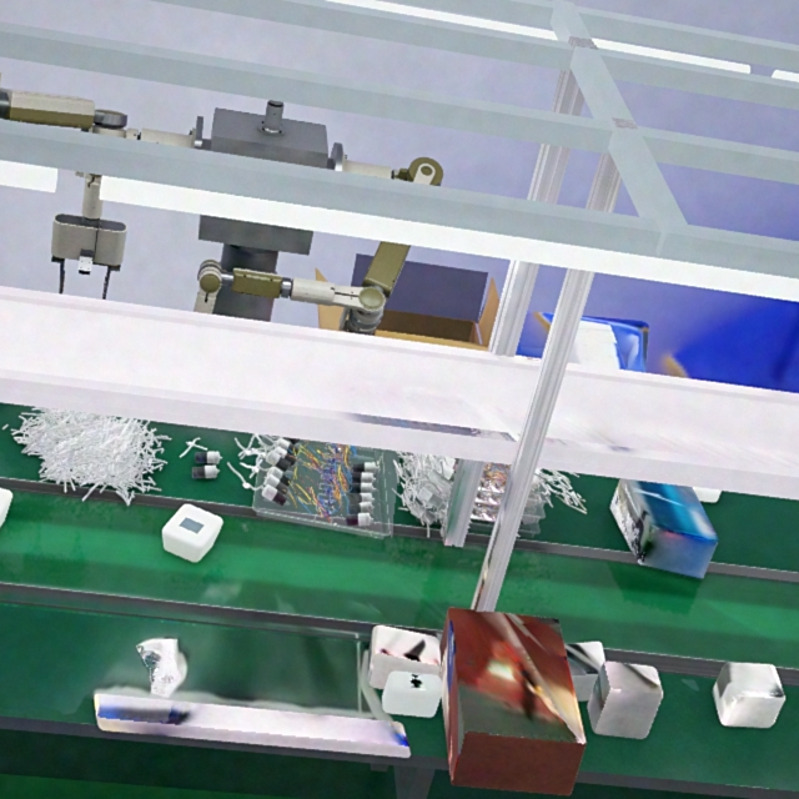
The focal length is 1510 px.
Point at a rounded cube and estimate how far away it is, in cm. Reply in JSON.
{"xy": [622, 692], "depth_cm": 284.9}
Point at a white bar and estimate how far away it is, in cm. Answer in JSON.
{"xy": [315, 737], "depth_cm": 272.2}
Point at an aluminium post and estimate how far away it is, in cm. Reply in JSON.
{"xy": [517, 295], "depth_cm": 298.2}
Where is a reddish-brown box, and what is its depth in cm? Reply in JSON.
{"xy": [527, 735], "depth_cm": 268.2}
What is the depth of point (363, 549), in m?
3.250
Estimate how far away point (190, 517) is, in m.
3.129
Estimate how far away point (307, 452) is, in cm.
343.3
